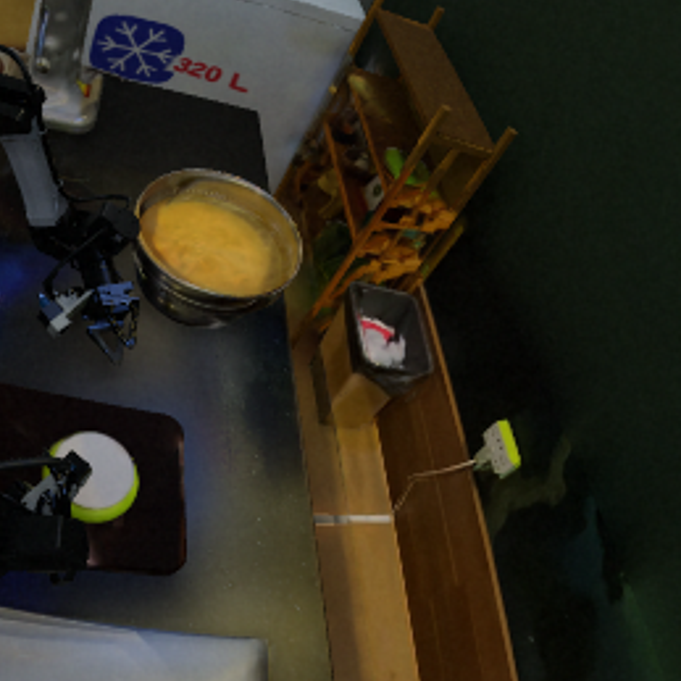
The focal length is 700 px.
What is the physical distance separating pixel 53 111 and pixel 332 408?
131.7 centimetres

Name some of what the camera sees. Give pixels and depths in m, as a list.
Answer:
- trash bin [356, 379]: 2.141 m
- round metal container [190, 277]: 1.171 m

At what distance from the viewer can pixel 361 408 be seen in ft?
7.569

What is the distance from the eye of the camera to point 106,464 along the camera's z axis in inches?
35.92

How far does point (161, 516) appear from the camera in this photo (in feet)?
3.079

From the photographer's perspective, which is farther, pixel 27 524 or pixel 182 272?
pixel 182 272

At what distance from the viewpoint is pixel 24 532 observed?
2.070 feet

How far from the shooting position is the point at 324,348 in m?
2.397

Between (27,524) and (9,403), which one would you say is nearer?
(27,524)

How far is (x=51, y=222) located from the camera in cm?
97.8

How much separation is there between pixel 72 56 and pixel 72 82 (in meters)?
0.071

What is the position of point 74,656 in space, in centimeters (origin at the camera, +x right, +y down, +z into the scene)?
(-33.3, 42.0, 80.7)

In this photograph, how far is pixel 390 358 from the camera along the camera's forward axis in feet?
7.435

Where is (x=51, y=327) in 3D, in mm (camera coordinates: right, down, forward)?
(-430, -16, 983)

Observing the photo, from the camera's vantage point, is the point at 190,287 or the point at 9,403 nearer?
the point at 9,403

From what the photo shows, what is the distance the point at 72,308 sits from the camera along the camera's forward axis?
998mm

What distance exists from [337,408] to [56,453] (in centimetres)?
145.7

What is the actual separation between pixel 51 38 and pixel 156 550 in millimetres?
1020
